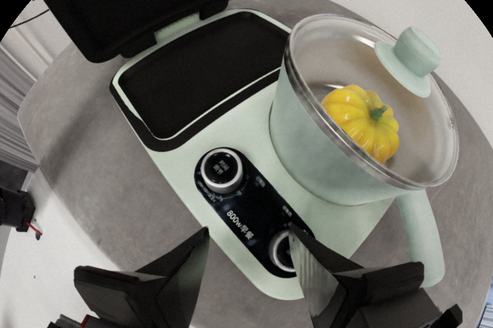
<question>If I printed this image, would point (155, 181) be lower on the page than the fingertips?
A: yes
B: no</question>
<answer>B</answer>
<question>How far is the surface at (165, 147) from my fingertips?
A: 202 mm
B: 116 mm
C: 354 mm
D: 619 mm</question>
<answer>B</answer>
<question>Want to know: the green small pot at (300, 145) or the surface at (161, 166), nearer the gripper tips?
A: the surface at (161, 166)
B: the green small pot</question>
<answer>B</answer>
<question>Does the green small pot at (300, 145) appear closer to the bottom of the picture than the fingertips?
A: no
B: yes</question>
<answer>A</answer>
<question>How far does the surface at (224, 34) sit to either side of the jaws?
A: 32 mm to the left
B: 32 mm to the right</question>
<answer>A</answer>
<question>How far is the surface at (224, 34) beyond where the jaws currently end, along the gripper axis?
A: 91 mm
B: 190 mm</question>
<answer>B</answer>
